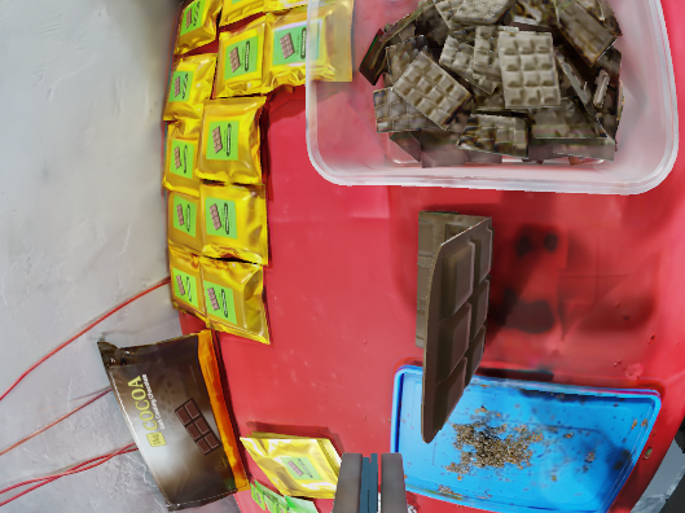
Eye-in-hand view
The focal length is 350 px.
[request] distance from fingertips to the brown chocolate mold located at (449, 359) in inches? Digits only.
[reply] 3.2
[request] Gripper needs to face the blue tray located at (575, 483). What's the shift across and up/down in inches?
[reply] right: 7.1; down: 7.0
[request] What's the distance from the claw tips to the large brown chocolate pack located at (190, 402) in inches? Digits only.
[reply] 15.2
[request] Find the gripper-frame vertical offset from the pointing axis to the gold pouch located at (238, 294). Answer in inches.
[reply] down: 1.1
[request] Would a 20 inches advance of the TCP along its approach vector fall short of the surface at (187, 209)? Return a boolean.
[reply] False
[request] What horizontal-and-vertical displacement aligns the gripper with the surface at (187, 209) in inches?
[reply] left: 8.8; up: 2.2
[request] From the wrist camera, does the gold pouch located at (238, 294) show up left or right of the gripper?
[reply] left
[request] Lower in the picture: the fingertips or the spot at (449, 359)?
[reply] The fingertips
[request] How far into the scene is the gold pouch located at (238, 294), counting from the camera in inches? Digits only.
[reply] 12.9
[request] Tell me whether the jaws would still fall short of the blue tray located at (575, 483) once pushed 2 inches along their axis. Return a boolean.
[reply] True
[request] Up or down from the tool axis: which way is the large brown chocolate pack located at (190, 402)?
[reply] down
